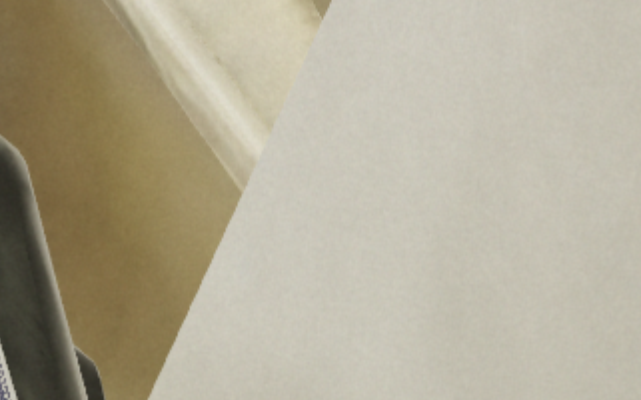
<question>The spot at pixel (232, 61) vs the spot at pixel (8, 291): is the first one nearer the camera? Write 1 for yes and 0 for no.</question>
<answer>0</answer>
<question>I want to know how far the spot at pixel (440, 371) is from the camera. (Unit: centimetres) No need to be exact.</question>
<answer>100</answer>
<question>For the spot at pixel (32, 333) and the spot at pixel (384, 227), whose distance to the camera is larger?</question>
<answer>spot at pixel (384, 227)</answer>
<question>Along the viewing direction, how far away is the spot at pixel (252, 207)? (Unit: centimetres) No need to be exact.</question>
<answer>114</answer>
<question>Estimate the distance from the camera to the spot at pixel (586, 195). (Unit: centimetres) No need to be exact.</question>
<answer>88</answer>
<question>What's the length of the vector from the spot at pixel (440, 371) to the spot at pixel (252, 207)? (Unit: centimetres) No need to be exact.</question>
<answer>16</answer>
